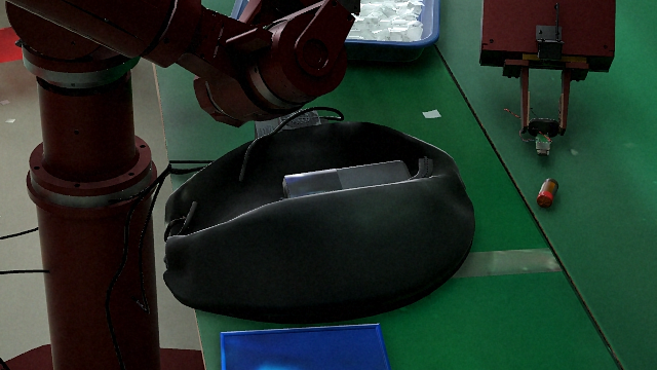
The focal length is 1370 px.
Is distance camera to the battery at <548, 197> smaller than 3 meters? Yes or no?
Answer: Yes.
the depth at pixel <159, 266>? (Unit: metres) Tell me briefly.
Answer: Depth: 2.60 meters.
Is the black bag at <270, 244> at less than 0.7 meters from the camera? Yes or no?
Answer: No.
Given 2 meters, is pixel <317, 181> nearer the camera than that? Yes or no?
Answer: Yes.
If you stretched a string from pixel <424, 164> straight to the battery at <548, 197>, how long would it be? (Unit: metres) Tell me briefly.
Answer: Best guess: 0.14 meters.
